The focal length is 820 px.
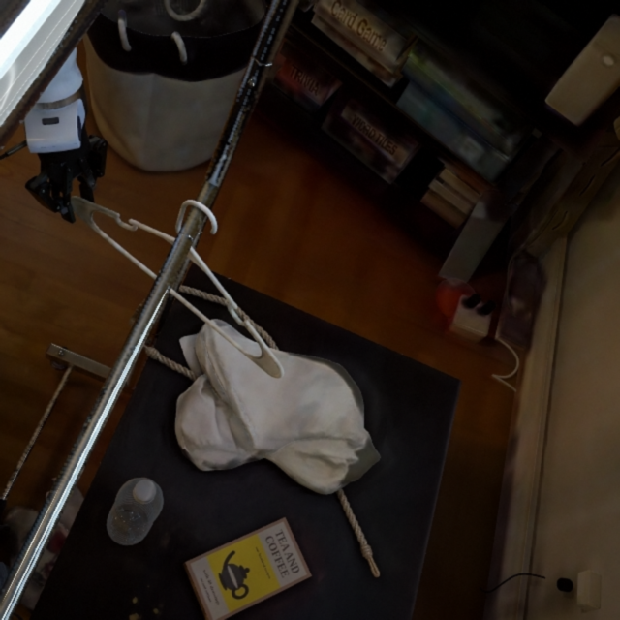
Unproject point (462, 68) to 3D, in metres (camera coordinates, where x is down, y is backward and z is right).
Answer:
(-0.538, -1.820, 0.340)

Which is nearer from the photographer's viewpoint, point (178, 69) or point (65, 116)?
point (65, 116)

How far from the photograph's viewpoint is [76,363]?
1672mm

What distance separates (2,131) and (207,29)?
7.027 feet

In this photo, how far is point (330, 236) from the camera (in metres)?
2.178

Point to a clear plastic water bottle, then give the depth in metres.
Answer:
(136, 517), 1.092 metres

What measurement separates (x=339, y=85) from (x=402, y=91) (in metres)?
0.230

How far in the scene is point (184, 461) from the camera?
1312 mm

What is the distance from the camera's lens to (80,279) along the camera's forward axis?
1.893m

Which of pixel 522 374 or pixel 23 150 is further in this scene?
pixel 522 374

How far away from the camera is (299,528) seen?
1.324 meters

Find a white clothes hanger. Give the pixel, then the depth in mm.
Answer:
[269,366], 1199 mm

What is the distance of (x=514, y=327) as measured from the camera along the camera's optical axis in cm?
220.1

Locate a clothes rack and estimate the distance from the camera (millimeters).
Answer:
(52,512), 818 millimeters

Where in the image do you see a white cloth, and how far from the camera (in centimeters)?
(279, 425), 133.0 centimeters

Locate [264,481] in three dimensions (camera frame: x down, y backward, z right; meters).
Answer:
(0.282, -1.340, -0.074)

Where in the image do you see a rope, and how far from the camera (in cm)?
[356, 527], 134.0 cm

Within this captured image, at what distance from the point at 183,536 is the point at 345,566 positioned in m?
0.267

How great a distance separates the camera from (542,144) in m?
1.894

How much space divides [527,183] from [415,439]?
0.862m

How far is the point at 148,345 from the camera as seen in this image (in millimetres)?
1497

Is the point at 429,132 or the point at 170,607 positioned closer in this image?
the point at 170,607
